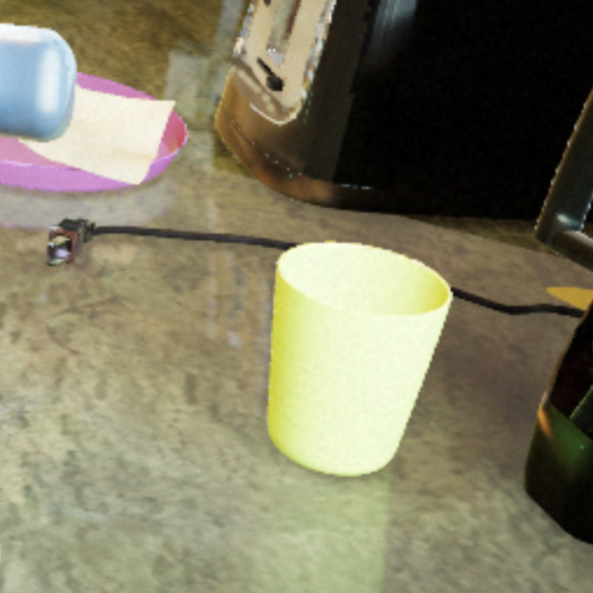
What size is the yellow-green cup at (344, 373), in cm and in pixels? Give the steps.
Actual size ≈ 10.5 cm
Edge pixels: (325, 473), (370, 247)
Apparent size = √((370 − 325)² + (473 − 247)²) = 230 px
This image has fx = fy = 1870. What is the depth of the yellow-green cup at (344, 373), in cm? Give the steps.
Depth = focal length × actual size ÷ apparent size = 1870 × 10.5 ÷ 230 = 85.4 cm
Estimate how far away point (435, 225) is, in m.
1.116
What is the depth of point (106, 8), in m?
1.468
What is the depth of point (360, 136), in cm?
109.2
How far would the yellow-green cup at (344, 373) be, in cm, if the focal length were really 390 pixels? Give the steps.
Depth = focal length × actual size ÷ apparent size = 390 × 10.5 ÷ 230 = 17.8 cm
